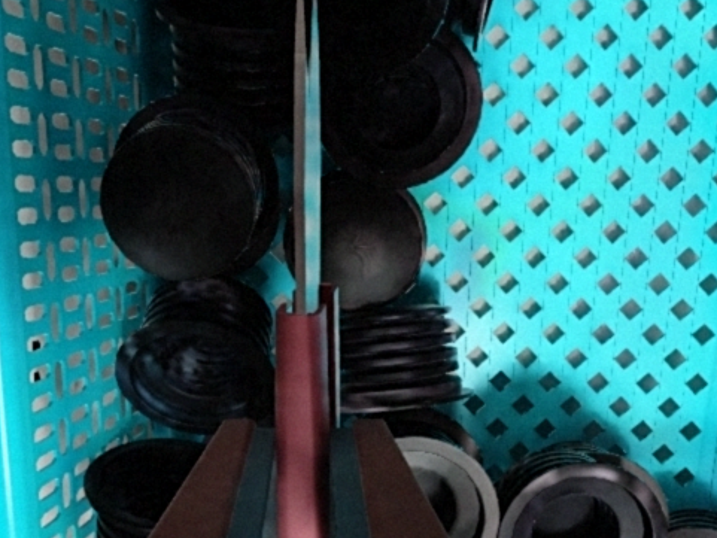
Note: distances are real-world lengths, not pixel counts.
The direct distance between pixel 376,54 and pixel 680,64 works out to 9 centimetres.
distance from pixel 698,87 to pixel 479,88 is roughly 6 centimetres
Of pixel 479,88 and pixel 507,386, the more remote from the camera is pixel 507,386.
Depth-wise, of pixel 70,52 and pixel 604,353, the nearer is pixel 70,52.
The z-distance from the camera to pixel 680,64 is 21 centimetres.
The camera's distance to pixel 698,87 comes out to 21 centimetres.
